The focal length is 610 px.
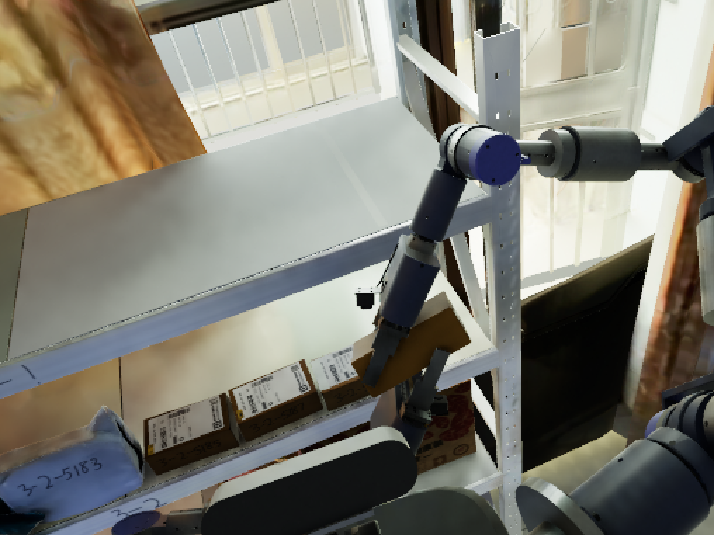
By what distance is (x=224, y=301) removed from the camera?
881 mm

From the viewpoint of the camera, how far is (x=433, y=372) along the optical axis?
773 millimetres

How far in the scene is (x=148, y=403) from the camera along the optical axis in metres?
1.227

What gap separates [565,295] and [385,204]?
1.136m

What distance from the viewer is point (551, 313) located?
184.7 cm

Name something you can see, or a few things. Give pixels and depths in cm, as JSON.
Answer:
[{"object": "brown box", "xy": [177, 443], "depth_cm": 107.4}, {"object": "white bagged parcel", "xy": [69, 459], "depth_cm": 101.8}]

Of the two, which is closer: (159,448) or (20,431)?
(159,448)

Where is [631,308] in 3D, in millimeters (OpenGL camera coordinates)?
(923, -137, -1998)

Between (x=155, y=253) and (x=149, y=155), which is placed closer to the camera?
(x=155, y=253)

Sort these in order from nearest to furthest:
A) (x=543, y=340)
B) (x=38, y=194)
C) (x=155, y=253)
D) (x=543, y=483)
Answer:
1. (x=543, y=483)
2. (x=155, y=253)
3. (x=38, y=194)
4. (x=543, y=340)

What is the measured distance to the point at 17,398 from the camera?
1304 millimetres

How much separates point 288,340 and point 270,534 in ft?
2.786

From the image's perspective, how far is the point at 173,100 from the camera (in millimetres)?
1081

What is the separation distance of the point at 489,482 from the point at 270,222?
898 millimetres

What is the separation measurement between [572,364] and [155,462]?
4.816ft

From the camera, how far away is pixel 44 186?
3.781 ft

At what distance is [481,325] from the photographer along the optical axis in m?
1.270

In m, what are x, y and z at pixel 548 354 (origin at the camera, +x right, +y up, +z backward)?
(0.633, -0.287, -1.983)
